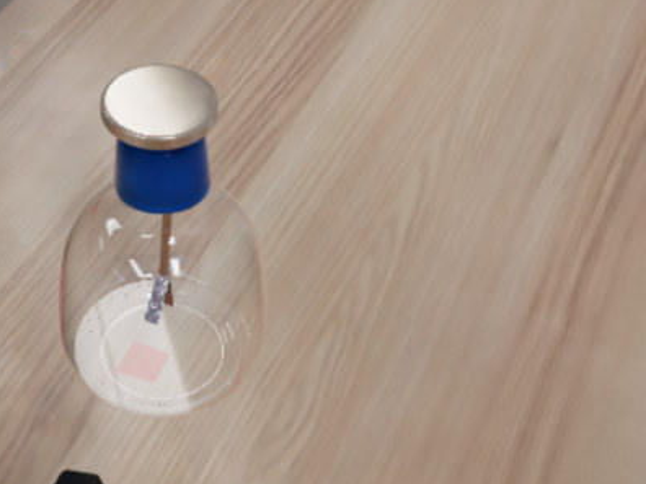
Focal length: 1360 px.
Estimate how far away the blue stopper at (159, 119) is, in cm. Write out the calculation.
Real size ≈ 6.1 cm
Edges: (159, 63), (159, 213)
Apparent size = 213 − 63 = 150 px
Distance from the camera = focal length × real size ÷ apparent size = 1360 × 6.1 ÷ 150 = 55.3 cm
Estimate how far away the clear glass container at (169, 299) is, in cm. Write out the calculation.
Real size ≈ 9.2 cm
Edges: (58, 299), (267, 299)
Apparent size = 267 − 58 = 209 px
Distance from the camera = focal length × real size ÷ apparent size = 1360 × 9.2 ÷ 209 = 59.9 cm
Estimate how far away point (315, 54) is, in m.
0.822
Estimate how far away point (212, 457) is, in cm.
60.4
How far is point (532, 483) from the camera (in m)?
0.600
